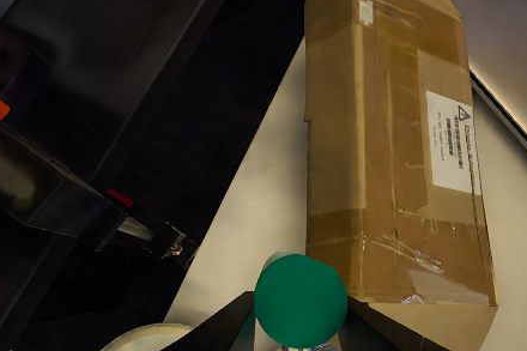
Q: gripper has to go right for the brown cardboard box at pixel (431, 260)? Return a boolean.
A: True
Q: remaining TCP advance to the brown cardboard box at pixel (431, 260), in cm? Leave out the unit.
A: 8.4
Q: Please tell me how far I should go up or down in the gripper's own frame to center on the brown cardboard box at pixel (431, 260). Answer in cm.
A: down: 1.2
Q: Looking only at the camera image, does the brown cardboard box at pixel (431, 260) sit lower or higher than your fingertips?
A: Higher
